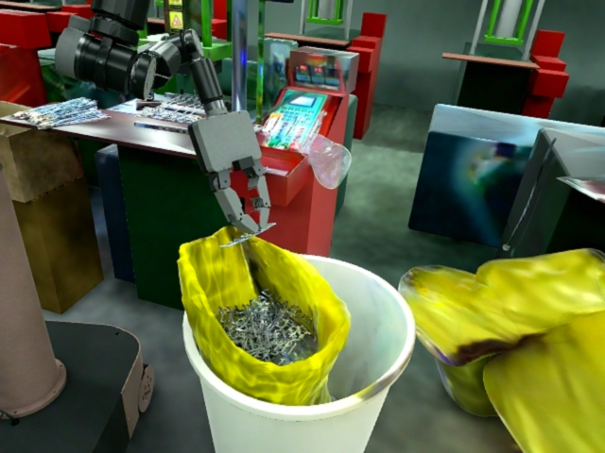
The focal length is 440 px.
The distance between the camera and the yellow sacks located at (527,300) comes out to 1.3 m.
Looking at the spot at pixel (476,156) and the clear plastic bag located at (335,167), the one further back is the spot at pixel (476,156).
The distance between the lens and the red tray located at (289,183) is 1.2 m.
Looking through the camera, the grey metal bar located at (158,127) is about 1.3 m away.
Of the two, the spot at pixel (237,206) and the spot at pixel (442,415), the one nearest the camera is the spot at pixel (237,206).
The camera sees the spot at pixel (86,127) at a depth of 1.3 m.
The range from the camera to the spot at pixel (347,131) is 2.3 m.
